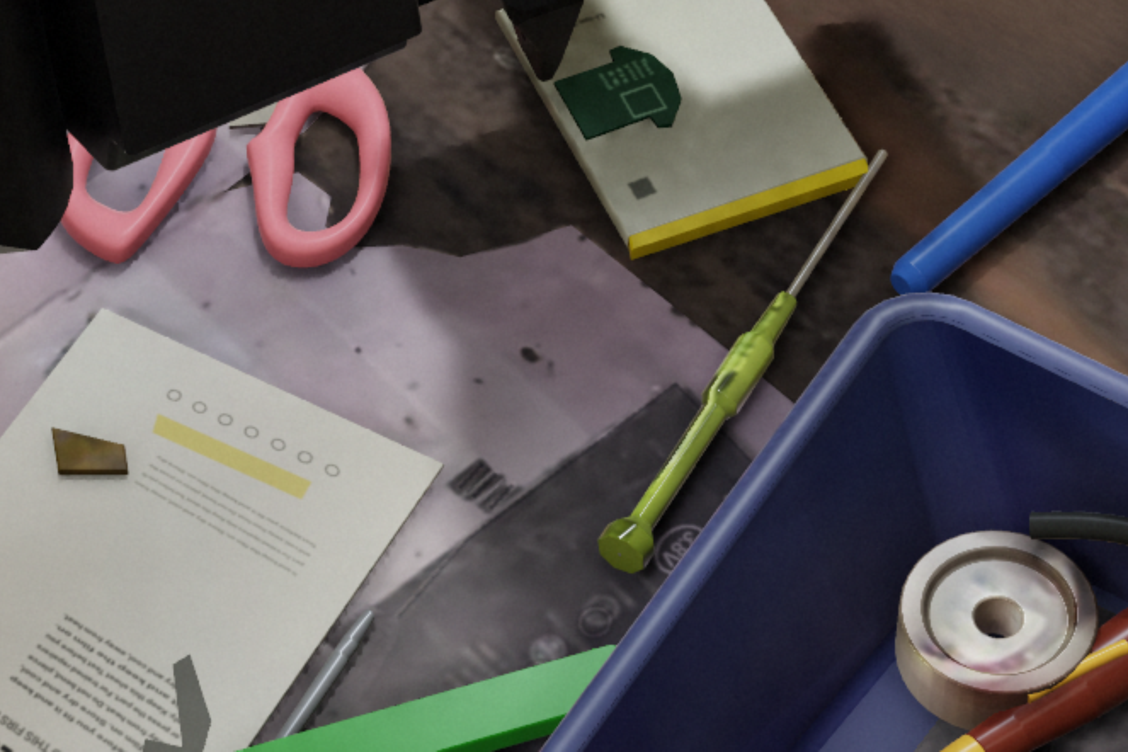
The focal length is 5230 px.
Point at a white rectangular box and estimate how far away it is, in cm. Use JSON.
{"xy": [654, 130], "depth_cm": 142.9}
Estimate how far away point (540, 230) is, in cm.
141.4
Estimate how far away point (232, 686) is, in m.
1.317
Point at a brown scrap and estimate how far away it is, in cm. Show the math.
Position in the image: (68, 456)
Opposite edges: (54, 450), (125, 450)
Size in the image = 125 - 54 = 71 px
True size ≈ 1.8 cm
Distance from the camera = focal length · true size / size in the image = 5230 · 1.8 / 71 = 132.6 cm
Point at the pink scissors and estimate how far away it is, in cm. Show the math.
Position in the image: (366, 101)
Opposite edges: (255, 201), (391, 145)
Size in the image = √((391 - 255)² + (201 - 145)²) = 147 px
True size ≈ 4.1 cm
Distance from the camera = focal length · true size / size in the image = 5230 · 4.1 / 147 = 145.9 cm
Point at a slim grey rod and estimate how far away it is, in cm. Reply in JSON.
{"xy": [290, 727], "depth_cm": 130.7}
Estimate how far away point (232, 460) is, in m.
1.361
